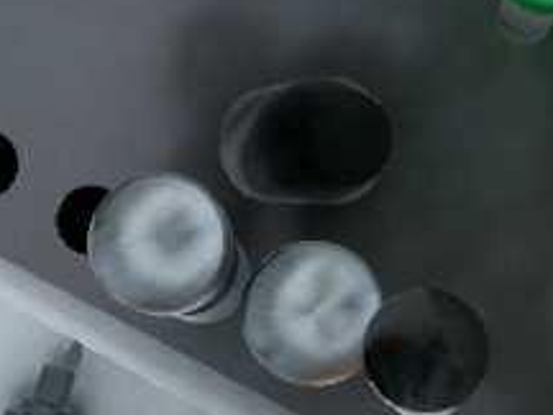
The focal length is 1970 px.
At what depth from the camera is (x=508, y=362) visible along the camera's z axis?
0.308 m

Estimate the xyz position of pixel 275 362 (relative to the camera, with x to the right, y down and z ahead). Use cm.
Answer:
(0.0, 1.9, 23.9)

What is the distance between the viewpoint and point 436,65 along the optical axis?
1.028ft

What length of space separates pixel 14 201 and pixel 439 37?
0.238ft

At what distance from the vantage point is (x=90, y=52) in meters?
0.316

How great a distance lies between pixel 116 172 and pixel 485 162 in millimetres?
58

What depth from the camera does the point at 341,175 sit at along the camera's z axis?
285 millimetres

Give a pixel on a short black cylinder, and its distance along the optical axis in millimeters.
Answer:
(316,121), 283 millimeters

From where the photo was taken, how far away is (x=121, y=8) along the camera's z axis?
1.038 ft

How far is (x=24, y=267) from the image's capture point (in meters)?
0.313

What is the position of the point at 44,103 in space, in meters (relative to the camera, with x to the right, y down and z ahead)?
(-0.037, -0.017, 0.316)

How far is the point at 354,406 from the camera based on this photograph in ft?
1.013

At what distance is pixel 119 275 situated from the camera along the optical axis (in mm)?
240
